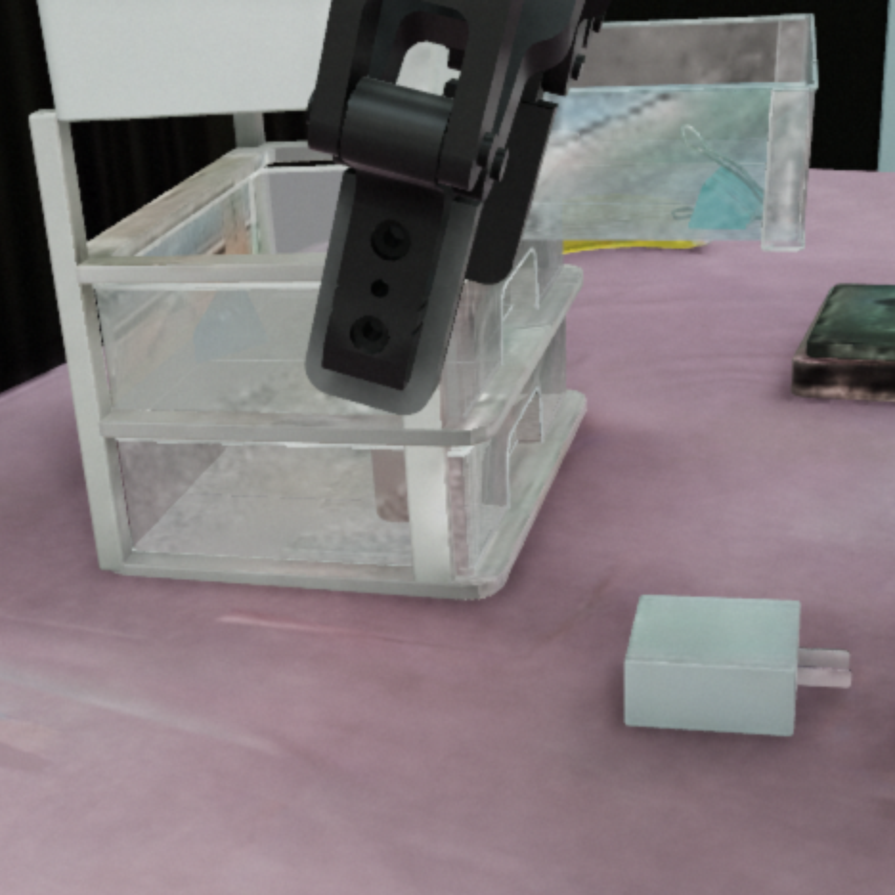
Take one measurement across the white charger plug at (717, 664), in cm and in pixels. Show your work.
True size ≈ 7.0 cm
Endpoints: (625, 661), (850, 670)
Size in the image = √((850 - 625)² + (670 - 661)²) = 225 px
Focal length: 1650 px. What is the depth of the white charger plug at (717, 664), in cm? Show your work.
Distance from the camera = focal length · true size / size in the image = 1650 · 7.0 / 225 = 51.3 cm
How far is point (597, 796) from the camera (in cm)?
49.5
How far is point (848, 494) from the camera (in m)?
0.67
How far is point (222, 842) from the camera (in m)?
0.49
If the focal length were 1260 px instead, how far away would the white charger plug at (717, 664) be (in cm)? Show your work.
Distance from the camera = focal length · true size / size in the image = 1260 · 7.0 / 225 = 39.2 cm
